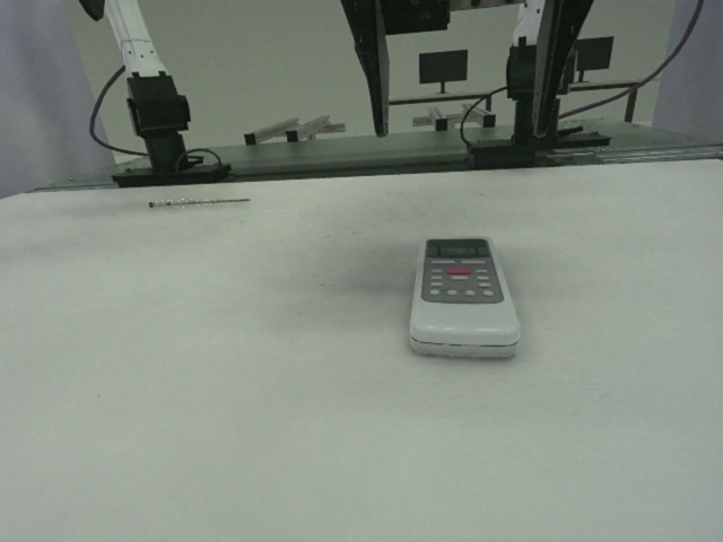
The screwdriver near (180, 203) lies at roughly 0.522 metres from the camera.
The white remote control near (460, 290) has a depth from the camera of 0.231 metres.
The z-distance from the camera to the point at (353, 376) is 0.195 metres.
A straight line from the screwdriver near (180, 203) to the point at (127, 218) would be 0.064 metres long.
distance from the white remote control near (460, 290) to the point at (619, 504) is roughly 0.123 metres
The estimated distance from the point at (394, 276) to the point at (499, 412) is 0.142 metres.
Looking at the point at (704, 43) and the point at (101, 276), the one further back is the point at (704, 43).
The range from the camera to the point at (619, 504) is 0.128 metres.
